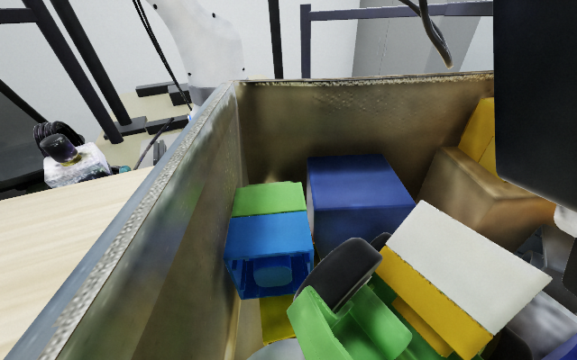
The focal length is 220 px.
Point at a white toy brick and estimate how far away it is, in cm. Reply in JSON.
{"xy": [470, 308], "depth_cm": 5.7}
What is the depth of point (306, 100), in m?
0.126
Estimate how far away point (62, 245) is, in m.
0.173
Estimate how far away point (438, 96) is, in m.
0.127
